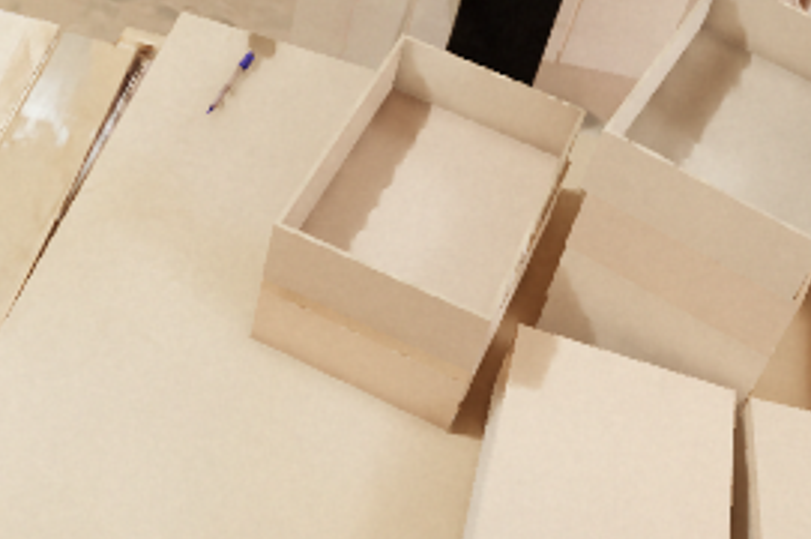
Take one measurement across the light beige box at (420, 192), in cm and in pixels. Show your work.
Real span ≈ 24.8 cm
Edge pixels: (326, 149), (529, 242)
Span in pixels = √((529 - 326)² + (242 - 149)²) = 223 px
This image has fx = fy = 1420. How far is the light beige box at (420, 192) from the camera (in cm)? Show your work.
Distance from the camera = focal length × real span / span in pixels = 1420 × 24.8 / 223 = 157.9 cm
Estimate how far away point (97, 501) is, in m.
1.339
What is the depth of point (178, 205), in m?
1.641
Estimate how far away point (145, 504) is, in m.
1.346
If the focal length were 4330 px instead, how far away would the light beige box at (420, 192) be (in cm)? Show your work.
Distance from the camera = focal length × real span / span in pixels = 4330 × 24.8 / 223 = 481.5 cm
